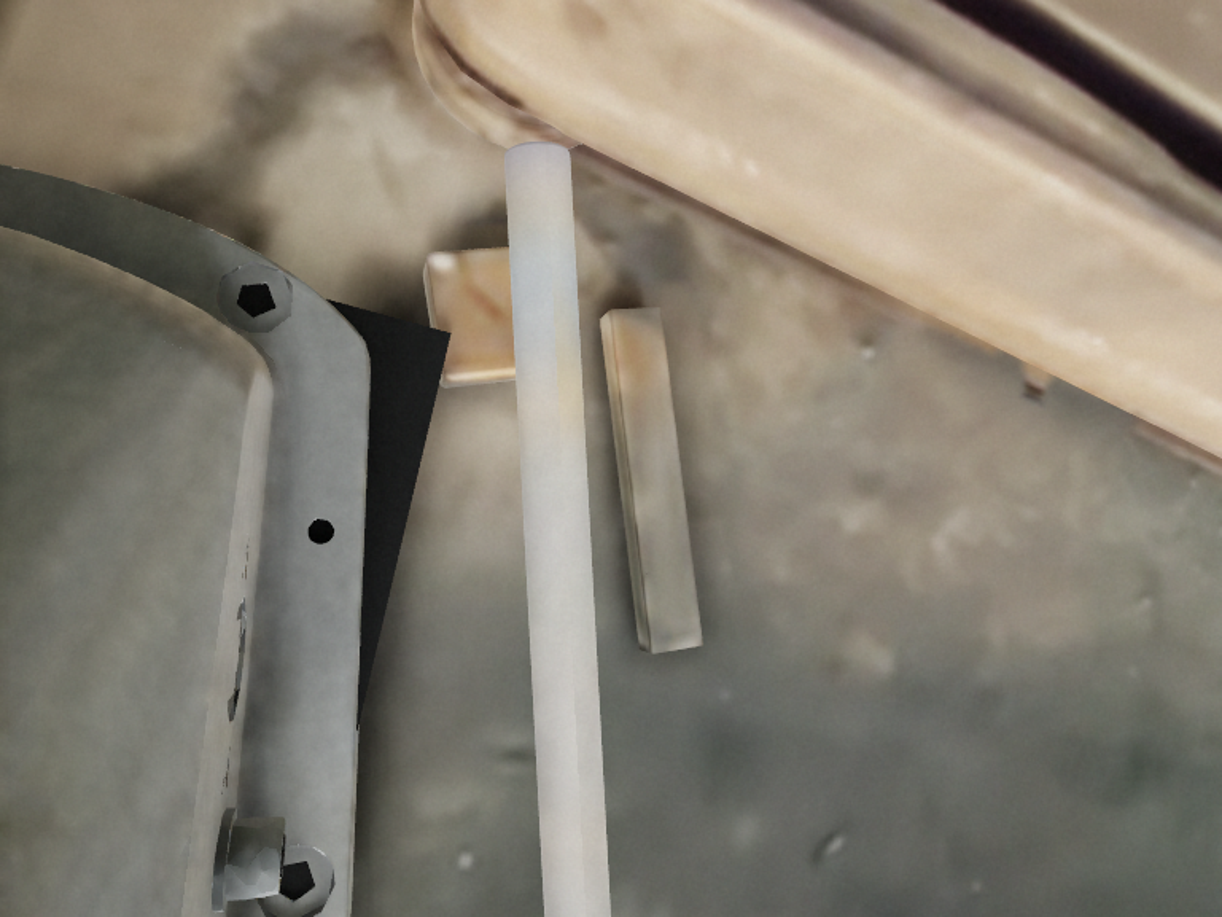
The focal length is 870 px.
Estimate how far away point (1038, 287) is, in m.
0.241
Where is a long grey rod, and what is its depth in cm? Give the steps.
Position in the image: (560, 616)
Endpoints: (523, 531), (590, 528)
Apparent span = √((590 − 523)² + (531 − 528)²) = 67 px
Physical span ≈ 1.1 cm
Depth = focal length × physical span ÷ apparent span = 870 × 1.1 ÷ 67 = 14.3 cm
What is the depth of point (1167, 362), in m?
0.255
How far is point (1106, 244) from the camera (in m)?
0.218
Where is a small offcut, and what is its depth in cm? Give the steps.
Position in the image: (665, 548)
Endpoints: (629, 309), (671, 651)
Apparent span = √((671 − 629)² + (651 − 309)²) = 345 px
Physical span ≈ 9.4 cm
Depth = focal length × physical span ÷ apparent span = 870 × 9.4 ÷ 345 = 23.7 cm
